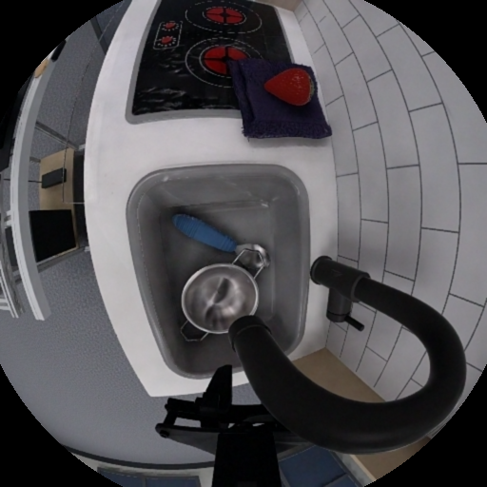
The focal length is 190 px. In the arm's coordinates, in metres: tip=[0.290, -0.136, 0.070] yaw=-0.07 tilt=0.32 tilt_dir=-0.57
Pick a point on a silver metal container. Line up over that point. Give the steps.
Silver metal container: at (237, 297)
Spot straight below the gripper: (217, 303)
Error right in the picture ≈ 0.028 m
Error up in the picture ≈ 0.007 m
Picture right, in the arm's axes = (cos(yaw), sin(yaw)) = (cos(-0.07), sin(-0.07)) = (0.998, -0.070)
Picture up, in the arm's axes = (-sin(yaw), cos(yaw)) = (0.070, 0.998)
Move = error right * picture right + error up * picture up = 0.028 * (0.998, -0.070) + 0.007 * (0.070, 0.998) = (0.028, 0.005) m
Goal = tip + move = (0.290, -0.136) + (0.028, 0.005) = (0.318, -0.131) m
Distance to move = sqrt(0.028^2 + 0.005^2) = 0.028 m
Lined up before the move (within 0.02 m)? 0.028 >= 0.02, so no
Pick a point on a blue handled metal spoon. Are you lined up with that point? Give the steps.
Blue handled metal spoon: at (198, 227)
Spot straight below the gripper: (217, 303)
Error right in the picture ≈ -0.022 m
Error up in the picture ≈ 0.107 m
Picture right, in the arm's axes = (cos(yaw), sin(yaw)) = (cos(-0.07), sin(-0.07)) = (0.998, -0.070)
Picture up, in the arm's axes = (-sin(yaw), cos(yaw)) = (0.070, 0.998)
Move = error right * picture right + error up * picture up = -0.022 * (0.998, -0.070) + 0.107 * (0.070, 0.998) = (-0.014, 0.108) m
Goal = tip + move = (0.290, -0.136) + (-0.014, 0.108) = (0.276, -0.028) m
Distance to move = sqrt((-0.014)^2 + 0.108^2) = 0.109 m
Lined up (within 0.02 m)? 0.109 >= 0.02, so no
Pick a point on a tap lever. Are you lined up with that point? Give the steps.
Tap lever: at (346, 317)
Spot straight below the gripper: (217, 303)
Error right in the picture ≈ 0.120 m
Error up in the picture ≈ 0.017 m (measured parallel to the ground, though from here the point appears below the landing spot)
Picture right, in the arm's axes = (cos(yaw), sin(yaw)) = (cos(-0.07), sin(-0.07)) = (0.998, -0.070)
Picture up, in the arm's axes = (-sin(yaw), cos(yaw)) = (0.070, 0.998)
Move = error right * picture right + error up * picture up = 0.120 * (0.998, -0.070) + 0.017 * (0.070, 0.998) = (0.121, 0.009) m
Goal = tip + move = (0.290, -0.136) + (0.121, 0.009) = (0.411, -0.127) m
Distance to move = sqrt(0.121^2 + 0.009^2) = 0.121 m
Lined up (within 0.02 m)? 0.121 >= 0.02, so no
